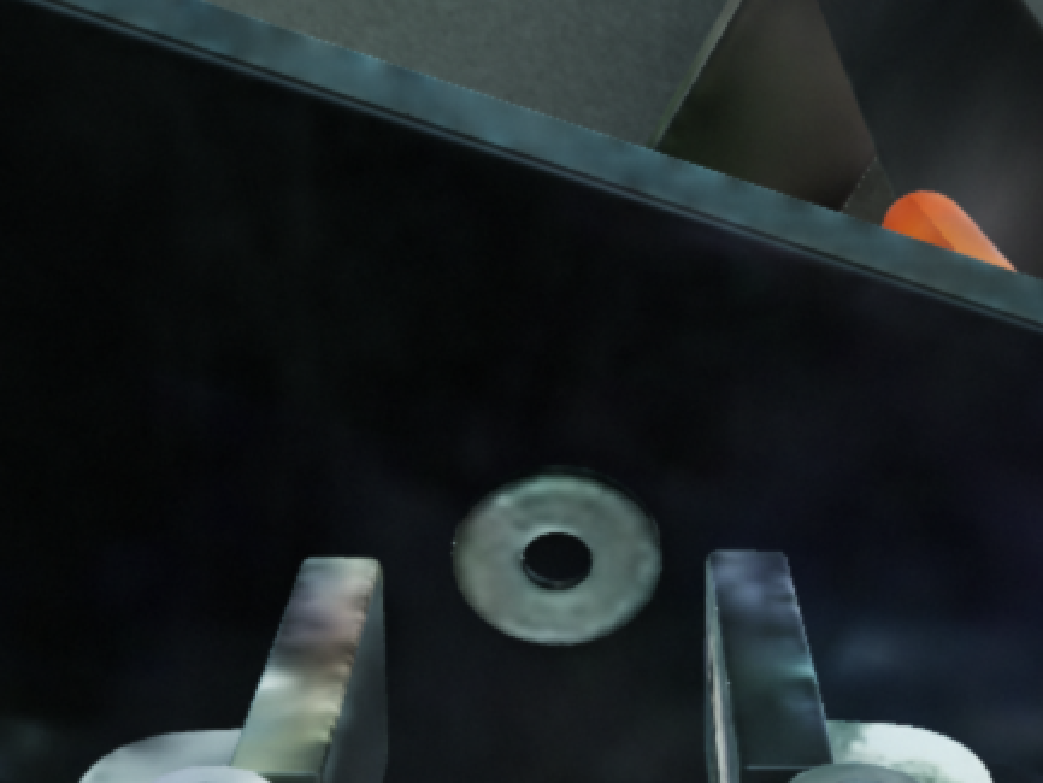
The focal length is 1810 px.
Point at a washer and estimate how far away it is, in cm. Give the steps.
Position in the image: (625, 557)
Endpoints: (453, 555), (661, 555)
Apparent size = 661 - 453 = 208 px
Real size ~ 2.0 cm
Distance from the camera = focal length * real size / apparent size = 1810 * 2.0 / 208 = 17.4 cm
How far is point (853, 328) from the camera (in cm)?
16.8
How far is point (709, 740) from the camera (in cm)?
16.6
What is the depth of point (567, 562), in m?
0.181
